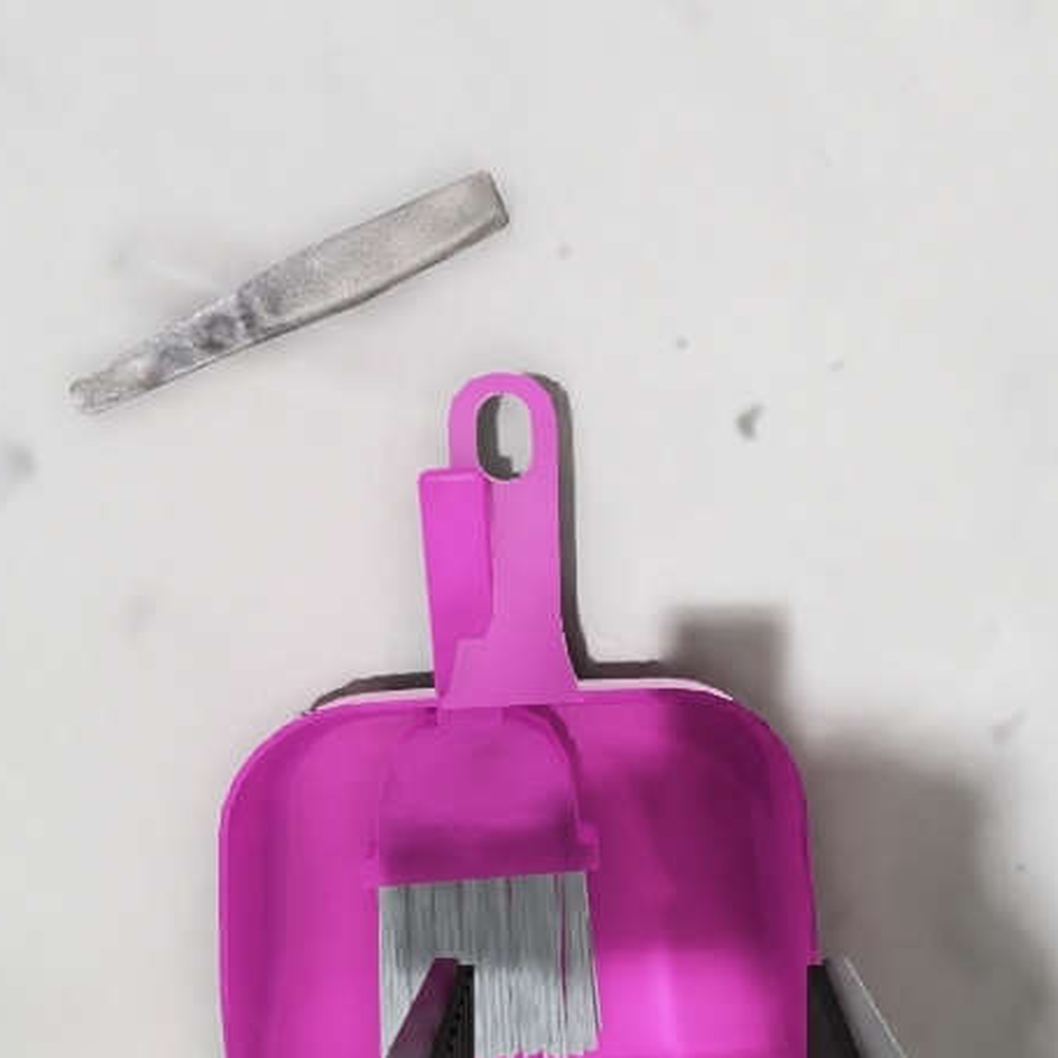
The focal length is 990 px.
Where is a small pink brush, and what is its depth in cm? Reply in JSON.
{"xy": [496, 761], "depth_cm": 21.5}
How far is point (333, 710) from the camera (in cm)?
20.6
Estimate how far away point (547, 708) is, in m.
0.231
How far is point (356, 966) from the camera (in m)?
0.230
